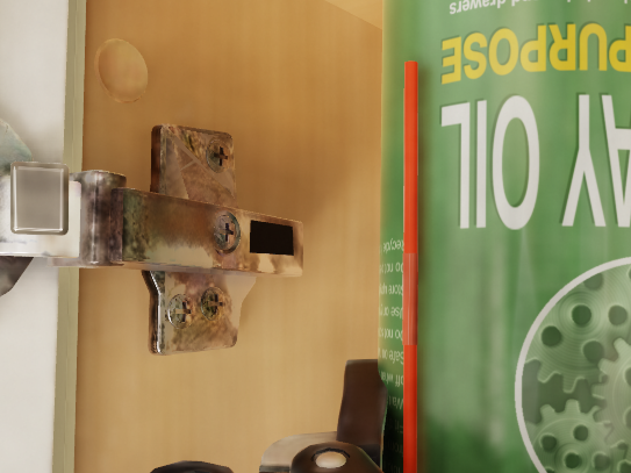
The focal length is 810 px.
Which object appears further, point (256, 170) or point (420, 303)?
point (256, 170)

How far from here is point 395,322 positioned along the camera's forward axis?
0.460 ft

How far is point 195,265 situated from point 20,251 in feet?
0.11

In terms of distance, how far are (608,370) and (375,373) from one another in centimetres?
4.5

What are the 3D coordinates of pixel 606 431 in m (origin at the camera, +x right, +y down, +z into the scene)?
(0.044, 0.029, 0.118)

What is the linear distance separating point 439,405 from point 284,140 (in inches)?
3.91

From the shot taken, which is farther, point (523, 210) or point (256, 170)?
point (256, 170)

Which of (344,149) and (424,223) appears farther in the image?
(344,149)

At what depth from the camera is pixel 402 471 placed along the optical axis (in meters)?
0.14

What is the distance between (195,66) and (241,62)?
15 mm

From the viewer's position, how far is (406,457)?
0.430ft

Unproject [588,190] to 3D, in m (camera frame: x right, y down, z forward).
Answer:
(0.042, -0.007, 0.122)

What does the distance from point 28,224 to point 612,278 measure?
0.09 metres

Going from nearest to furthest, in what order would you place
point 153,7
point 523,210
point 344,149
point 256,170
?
point 523,210, point 153,7, point 256,170, point 344,149

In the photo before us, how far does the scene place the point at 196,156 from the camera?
181 millimetres

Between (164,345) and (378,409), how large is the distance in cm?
5.6

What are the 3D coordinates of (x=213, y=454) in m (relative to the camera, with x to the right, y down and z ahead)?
(-0.023, 0.050, 0.184)

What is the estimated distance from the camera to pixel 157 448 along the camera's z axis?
6.77 inches

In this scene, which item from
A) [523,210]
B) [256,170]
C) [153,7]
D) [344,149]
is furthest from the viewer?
[344,149]

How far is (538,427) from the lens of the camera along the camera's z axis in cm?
12.0

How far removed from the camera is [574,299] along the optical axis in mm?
120

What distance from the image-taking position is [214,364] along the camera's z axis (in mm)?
186

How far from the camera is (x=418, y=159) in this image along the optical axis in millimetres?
137
